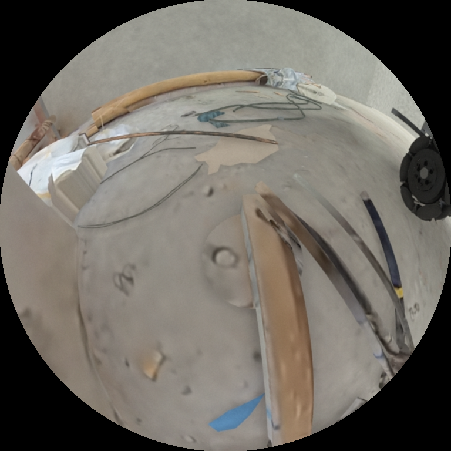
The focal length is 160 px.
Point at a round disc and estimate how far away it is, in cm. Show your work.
Location: (234, 263)
Edge pixels: (203, 268), (248, 261)
Span in the image = √((248 − 203)² + (268 − 261)²) = 46 px
Actual span ≈ 3.4 cm
Distance from the camera = focal length × actual span / span in the image = 160 × 3.4 / 46 = 11.8 cm
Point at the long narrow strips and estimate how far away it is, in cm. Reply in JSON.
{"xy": [366, 327], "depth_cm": 5.0}
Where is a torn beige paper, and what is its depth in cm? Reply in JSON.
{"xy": [253, 150], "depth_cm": 19.1}
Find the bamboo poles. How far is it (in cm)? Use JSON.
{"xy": [182, 85], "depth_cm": 40.7}
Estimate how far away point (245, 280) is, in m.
0.104
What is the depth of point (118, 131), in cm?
19.9
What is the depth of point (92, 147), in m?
0.156
